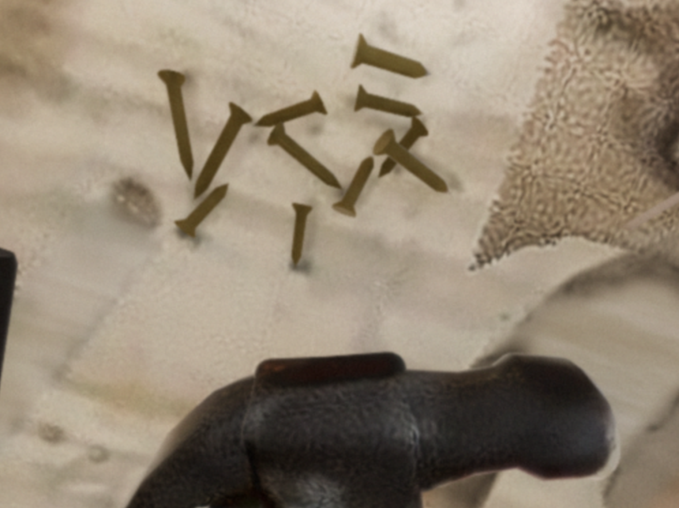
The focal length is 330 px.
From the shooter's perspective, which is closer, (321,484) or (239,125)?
(321,484)

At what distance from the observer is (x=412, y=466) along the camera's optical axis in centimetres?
5.9

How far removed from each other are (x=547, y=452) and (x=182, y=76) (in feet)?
0.395

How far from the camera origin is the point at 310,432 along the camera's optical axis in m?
0.061

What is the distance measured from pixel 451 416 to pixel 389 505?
0.023m

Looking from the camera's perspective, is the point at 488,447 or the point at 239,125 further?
the point at 239,125

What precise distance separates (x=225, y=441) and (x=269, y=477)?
0.012m

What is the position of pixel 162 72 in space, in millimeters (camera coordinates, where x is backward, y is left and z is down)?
(-88, 41, -40)

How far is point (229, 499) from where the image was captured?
65mm

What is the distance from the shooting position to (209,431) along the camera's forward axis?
0.220 feet

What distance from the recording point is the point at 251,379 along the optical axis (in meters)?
0.077

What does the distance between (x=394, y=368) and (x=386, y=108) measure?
0.063 metres

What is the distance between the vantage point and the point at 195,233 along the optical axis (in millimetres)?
89

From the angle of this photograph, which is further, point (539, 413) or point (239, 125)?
point (239, 125)

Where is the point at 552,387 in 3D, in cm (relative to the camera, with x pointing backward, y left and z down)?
(-6.7, -4.8, 3.1)

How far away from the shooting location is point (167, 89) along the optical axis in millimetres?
90

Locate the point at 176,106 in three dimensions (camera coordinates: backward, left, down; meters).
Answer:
(-0.089, 0.039, -0.033)

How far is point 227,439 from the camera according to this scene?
6.5 cm

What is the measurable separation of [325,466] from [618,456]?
0.220ft

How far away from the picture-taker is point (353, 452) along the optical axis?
0.059 m
